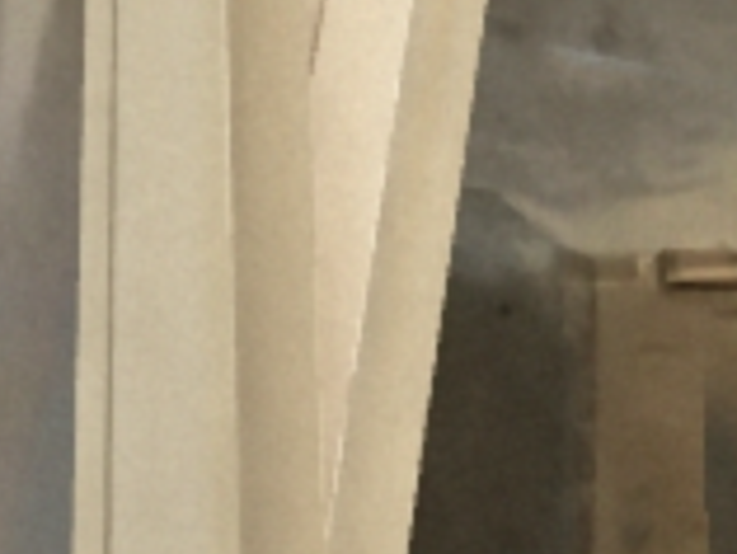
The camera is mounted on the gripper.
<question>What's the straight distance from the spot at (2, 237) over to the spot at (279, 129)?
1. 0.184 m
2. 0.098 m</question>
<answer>2.</answer>
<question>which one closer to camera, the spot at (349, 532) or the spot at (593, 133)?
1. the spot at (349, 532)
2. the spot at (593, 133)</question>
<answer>1.</answer>
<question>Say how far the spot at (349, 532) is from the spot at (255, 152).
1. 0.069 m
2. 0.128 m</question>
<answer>1.</answer>
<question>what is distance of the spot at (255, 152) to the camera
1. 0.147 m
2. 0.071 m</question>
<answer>1.</answer>
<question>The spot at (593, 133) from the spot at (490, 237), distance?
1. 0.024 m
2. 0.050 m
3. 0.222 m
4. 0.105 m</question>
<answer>3.</answer>
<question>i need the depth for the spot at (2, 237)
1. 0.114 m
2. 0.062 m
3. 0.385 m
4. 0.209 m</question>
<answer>4.</answer>
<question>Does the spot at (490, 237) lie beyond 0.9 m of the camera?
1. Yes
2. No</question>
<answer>1.</answer>
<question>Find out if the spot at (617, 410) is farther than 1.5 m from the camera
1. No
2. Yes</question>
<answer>1.</answer>
